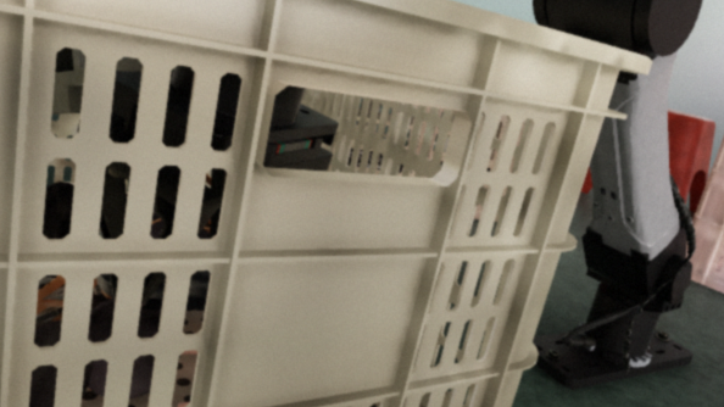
(1) How far from the camera would you say pixel [374, 205] is?
Solution: about 25.9 centimetres
(2) Where along the depth axis is pixel [694, 210], counting from the camera?
Solution: about 145.5 centimetres
(3) Of the two, pixel [513, 109] and pixel [0, 247], which one is farther back?
Solution: pixel [513, 109]
